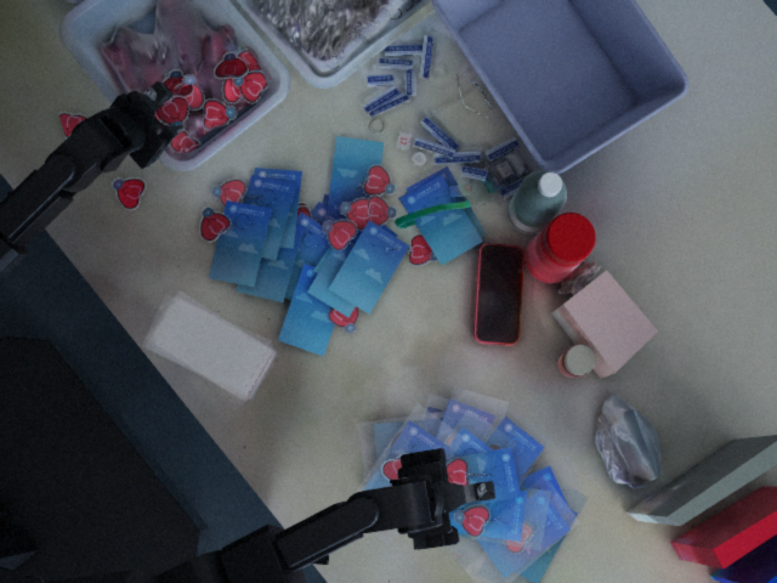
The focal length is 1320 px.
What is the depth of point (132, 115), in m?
2.004
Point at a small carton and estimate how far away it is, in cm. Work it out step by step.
Location: (591, 322)
Opposite edges: (579, 292), (631, 357)
Apparent size = √((631 − 579)² + (357 − 292)²) = 83 px
Actual size ≈ 13.0 cm
Distance = focal length × actual size ÷ apparent size = 1320 × 13.0 ÷ 83 = 206.7 cm
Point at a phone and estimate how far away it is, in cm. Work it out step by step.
Location: (495, 264)
Opposite edges: (496, 344), (501, 244)
Apparent size = √((501 − 496)² + (344 − 244)²) = 100 px
Actual size ≈ 16.7 cm
Distance = focal length × actual size ÷ apparent size = 1320 × 16.7 ÷ 100 = 220.4 cm
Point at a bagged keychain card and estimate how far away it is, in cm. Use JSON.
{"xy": [474, 430], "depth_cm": 211.9}
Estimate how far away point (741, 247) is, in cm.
221.7
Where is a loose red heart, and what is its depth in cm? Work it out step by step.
Location: (136, 188)
Opposite edges: (128, 177), (128, 210)
Apparent size = 210 − 177 = 33 px
Actual size ≈ 5.5 cm
Distance = focal length × actual size ÷ apparent size = 1320 × 5.5 ÷ 33 = 220.0 cm
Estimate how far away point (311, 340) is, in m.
2.151
